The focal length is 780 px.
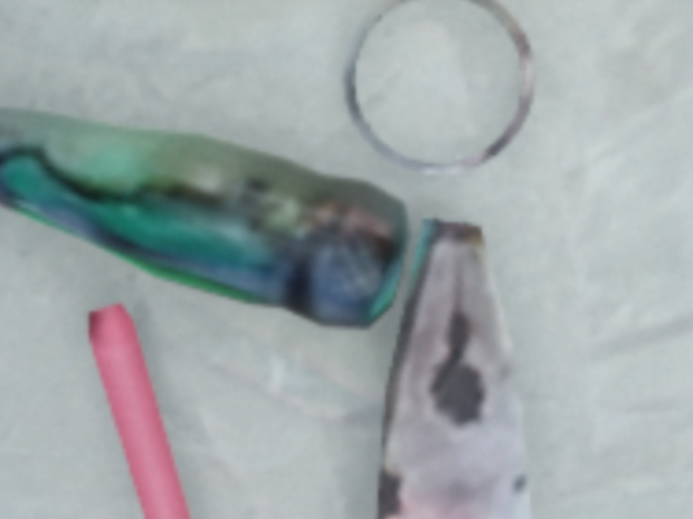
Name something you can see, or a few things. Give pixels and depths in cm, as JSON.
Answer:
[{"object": "thin pink handled screwdriver", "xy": [135, 379], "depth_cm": 18.4}, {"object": "red handled pliers", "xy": [442, 446], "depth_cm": 17.2}, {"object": "green handled screwdriver", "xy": [235, 220], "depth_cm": 15.6}]

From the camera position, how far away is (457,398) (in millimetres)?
171

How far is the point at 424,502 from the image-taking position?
17.4cm

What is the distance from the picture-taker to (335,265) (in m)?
0.153

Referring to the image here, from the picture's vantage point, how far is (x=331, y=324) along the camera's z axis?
0.163m

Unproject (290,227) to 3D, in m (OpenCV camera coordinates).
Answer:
(-0.010, -0.006, 0.155)

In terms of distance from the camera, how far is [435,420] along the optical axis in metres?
0.172

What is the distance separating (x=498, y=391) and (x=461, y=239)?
34 millimetres

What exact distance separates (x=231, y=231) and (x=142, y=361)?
48 mm

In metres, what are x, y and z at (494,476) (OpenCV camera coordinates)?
(0.033, 0.046, 0.171)

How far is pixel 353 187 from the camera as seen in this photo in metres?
0.160

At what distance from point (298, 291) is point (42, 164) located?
0.058 metres

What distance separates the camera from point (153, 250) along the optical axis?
16.1 centimetres

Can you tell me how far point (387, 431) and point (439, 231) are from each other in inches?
1.76

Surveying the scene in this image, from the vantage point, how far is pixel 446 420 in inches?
6.76
